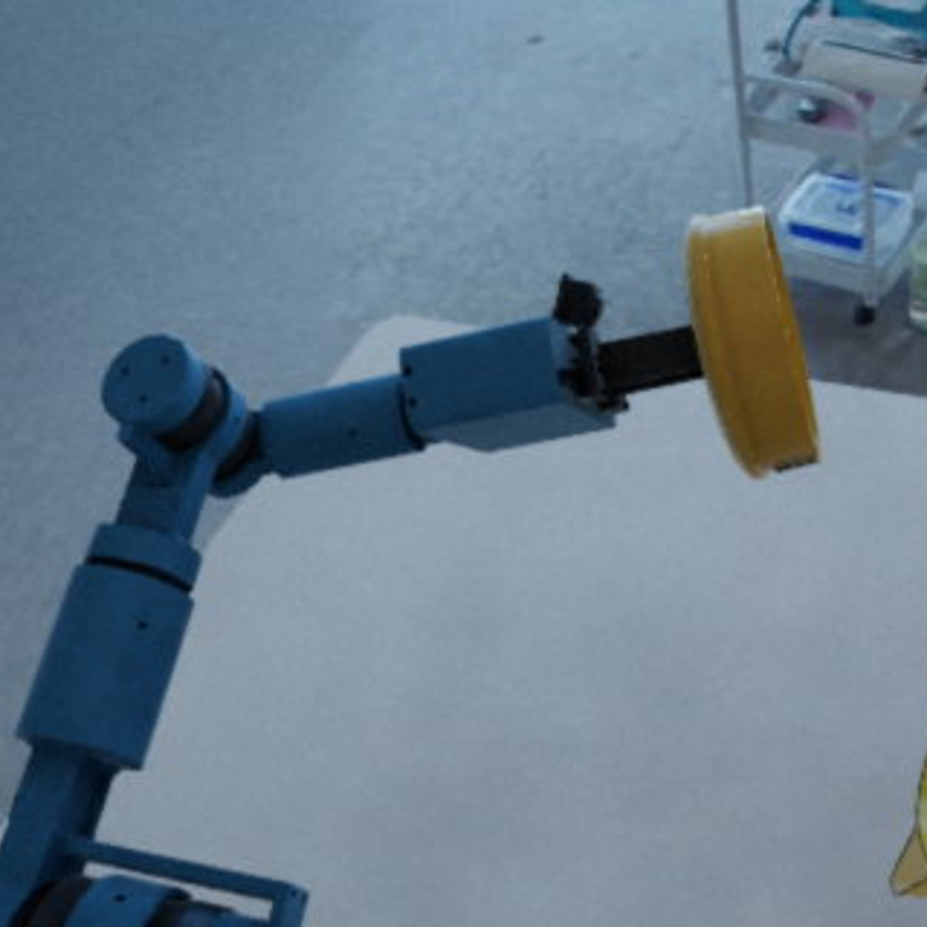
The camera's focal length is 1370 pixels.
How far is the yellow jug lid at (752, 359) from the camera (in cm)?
71.1
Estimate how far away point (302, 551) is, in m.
1.23
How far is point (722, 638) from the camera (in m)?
1.08
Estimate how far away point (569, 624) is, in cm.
112.0
